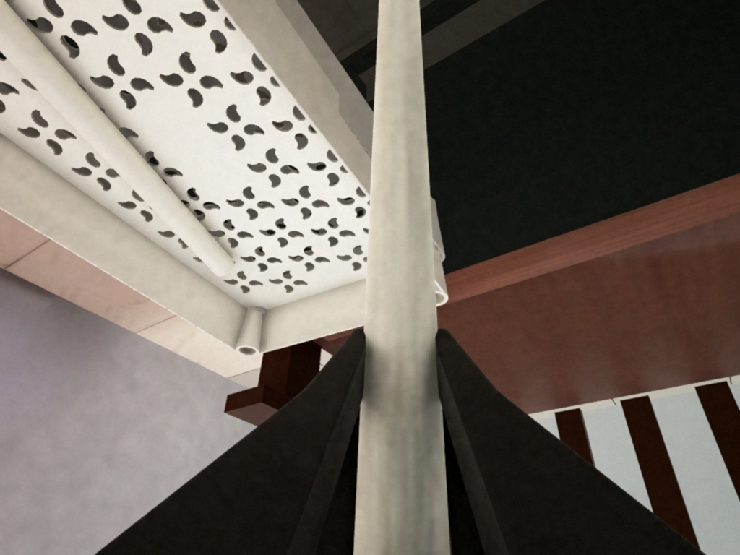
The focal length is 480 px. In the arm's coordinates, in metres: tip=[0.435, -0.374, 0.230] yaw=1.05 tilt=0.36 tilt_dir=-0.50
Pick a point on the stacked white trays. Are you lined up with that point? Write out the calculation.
Stacked white trays: pixel (60, 180)
Spot straight below the gripper: (394, 9)
Gap right in the image: about -0.212 m
Gap up in the image: about -0.091 m
Image right, in the arm's axes = (cos(yaw), sin(yaw)) = (cos(1.05), sin(1.05)) = (0.498, 0.867)
Image up, in the arm's axes = (-sin(yaw), cos(yaw)) = (-0.867, 0.498)
Move = gap right * image right + gap up * image up = -0.212 * (0.498, 0.867) + (-0.091) * (-0.867, 0.498) = (-0.027, -0.229) m
New position = tip + move = (0.435, -0.374) + (-0.027, -0.229) = (0.408, -0.603) m
Distance to move = sqrt((-0.027)^2 + (-0.229)^2) = 0.231 m
Lined up (within 0.02 m)? 0.231 >= 0.02, so no
